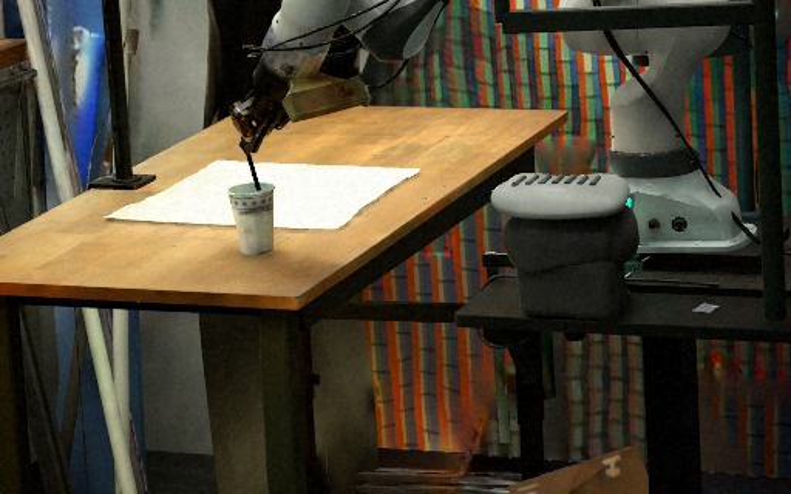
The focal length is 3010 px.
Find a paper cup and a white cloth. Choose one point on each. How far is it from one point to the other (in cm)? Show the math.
Paper cup: at (246, 203), depth ≈ 433.9 cm
White cloth: at (326, 192), depth ≈ 471.3 cm
Difference across the image ≈ 11.0 cm
Depth difference = 471.3 − 433.9 = 37.4 cm
Distance = √(difference across the image² + depth difference²) = √(11.0² + 37.4²) = 39.0 cm
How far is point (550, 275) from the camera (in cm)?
423.1
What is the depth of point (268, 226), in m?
4.361
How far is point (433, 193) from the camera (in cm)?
467.0
